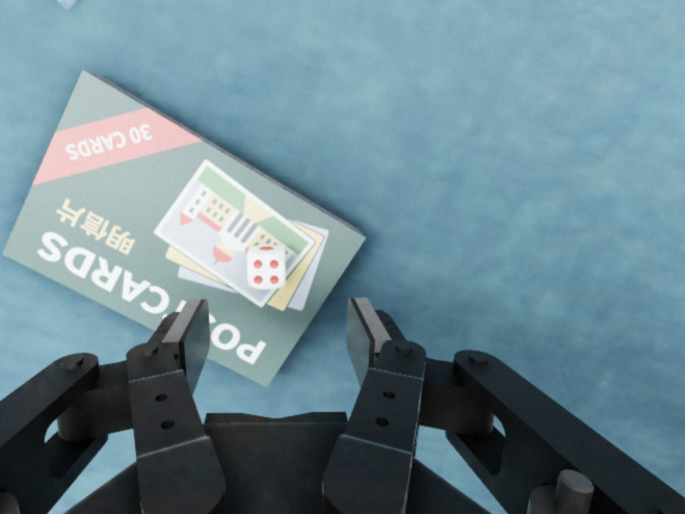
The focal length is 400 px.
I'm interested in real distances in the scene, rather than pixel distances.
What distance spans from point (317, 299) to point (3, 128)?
17.2 centimetres

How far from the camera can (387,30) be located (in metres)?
0.19

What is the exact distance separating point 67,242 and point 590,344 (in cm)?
28.2

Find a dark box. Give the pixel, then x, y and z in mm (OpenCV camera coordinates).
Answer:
(185,229), at (-77, -13, 179)

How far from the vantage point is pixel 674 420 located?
0.27 m

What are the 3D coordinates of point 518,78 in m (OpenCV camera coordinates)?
(0.078, -0.085, 0.203)

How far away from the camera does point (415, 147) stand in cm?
20.4

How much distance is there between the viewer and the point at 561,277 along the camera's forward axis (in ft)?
0.78

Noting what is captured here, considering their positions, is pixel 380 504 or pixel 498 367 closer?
pixel 380 504

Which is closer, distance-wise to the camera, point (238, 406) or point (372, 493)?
point (372, 493)

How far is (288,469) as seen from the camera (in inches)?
2.87

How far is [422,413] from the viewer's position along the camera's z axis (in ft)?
0.38

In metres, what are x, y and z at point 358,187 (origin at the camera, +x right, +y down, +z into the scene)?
(0.003, -0.035, 0.204)

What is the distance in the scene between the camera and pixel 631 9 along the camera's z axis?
20.3cm

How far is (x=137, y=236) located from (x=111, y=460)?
0.15m

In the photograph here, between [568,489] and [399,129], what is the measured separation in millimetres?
160

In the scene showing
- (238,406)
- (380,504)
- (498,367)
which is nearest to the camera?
(380,504)

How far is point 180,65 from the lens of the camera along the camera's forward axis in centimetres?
17.4
